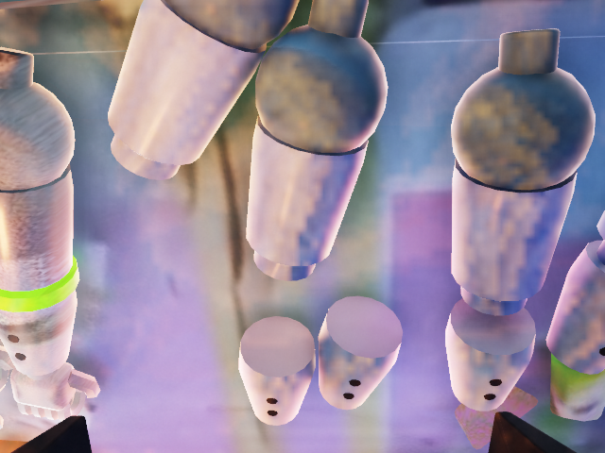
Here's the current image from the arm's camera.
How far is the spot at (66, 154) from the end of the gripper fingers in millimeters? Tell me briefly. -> roughly 110 millimeters
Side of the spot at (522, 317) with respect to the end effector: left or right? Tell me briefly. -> From what I can see, right.
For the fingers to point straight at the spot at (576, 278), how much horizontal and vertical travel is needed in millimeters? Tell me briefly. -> Move 96 millimeters right and 7 millimeters up.
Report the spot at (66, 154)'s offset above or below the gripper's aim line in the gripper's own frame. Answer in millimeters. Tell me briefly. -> It's 48 millimeters up.
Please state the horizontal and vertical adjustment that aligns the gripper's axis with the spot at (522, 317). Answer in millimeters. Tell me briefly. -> It's 83 millimeters right and 11 millimeters down.
